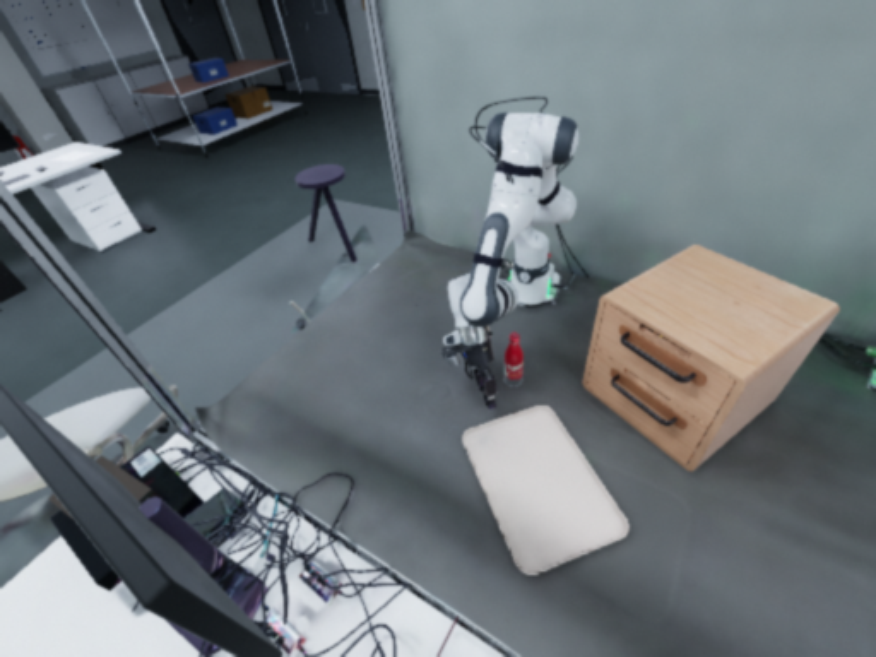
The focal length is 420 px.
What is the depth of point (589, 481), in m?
1.004
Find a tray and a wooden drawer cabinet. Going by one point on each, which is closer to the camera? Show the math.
Tray: at (546, 524), depth ≈ 94.1 cm
Wooden drawer cabinet: at (765, 337), depth ≈ 84.8 cm
Compare the depths: 84.8 < 94.1
Answer: wooden drawer cabinet
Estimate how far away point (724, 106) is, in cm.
108.3
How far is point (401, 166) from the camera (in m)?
1.722
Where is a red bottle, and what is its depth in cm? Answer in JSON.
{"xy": [515, 372], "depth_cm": 119.8}
